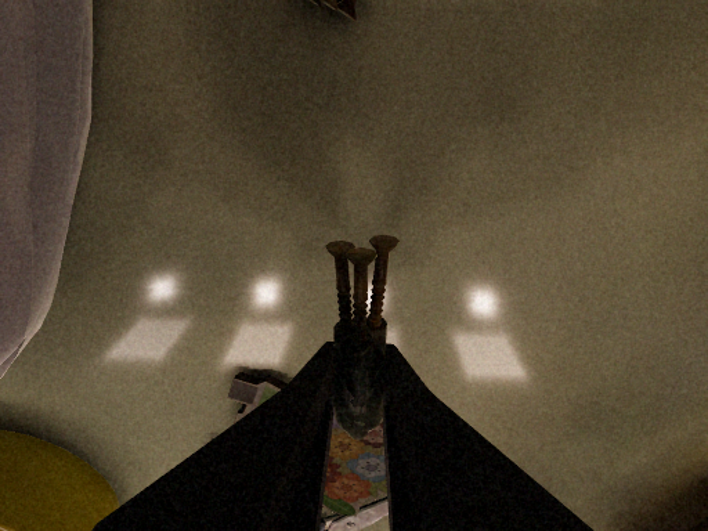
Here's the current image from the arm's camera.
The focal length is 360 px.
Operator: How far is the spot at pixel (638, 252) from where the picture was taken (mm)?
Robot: 146
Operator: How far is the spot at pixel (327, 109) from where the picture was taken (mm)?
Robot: 128
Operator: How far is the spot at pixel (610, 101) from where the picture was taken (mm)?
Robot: 122
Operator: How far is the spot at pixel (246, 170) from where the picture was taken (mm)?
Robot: 139
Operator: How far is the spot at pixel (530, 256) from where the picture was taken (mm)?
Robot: 149
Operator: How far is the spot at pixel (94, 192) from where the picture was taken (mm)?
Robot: 146
